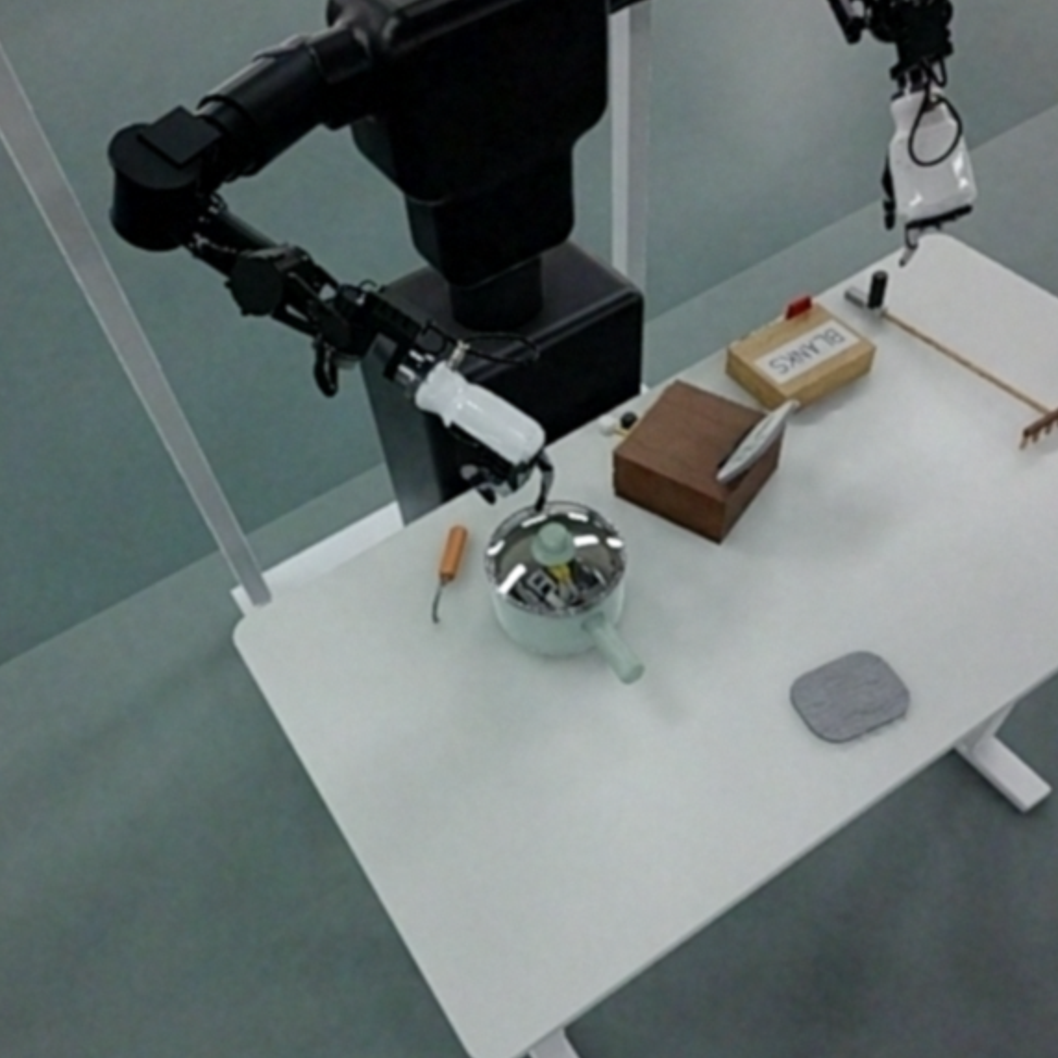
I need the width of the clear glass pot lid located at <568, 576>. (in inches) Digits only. 6.1
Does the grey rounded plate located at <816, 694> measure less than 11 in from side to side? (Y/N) Y
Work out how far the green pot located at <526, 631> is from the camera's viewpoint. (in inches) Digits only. 44.0
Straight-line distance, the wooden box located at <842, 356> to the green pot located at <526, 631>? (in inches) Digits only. 23.0
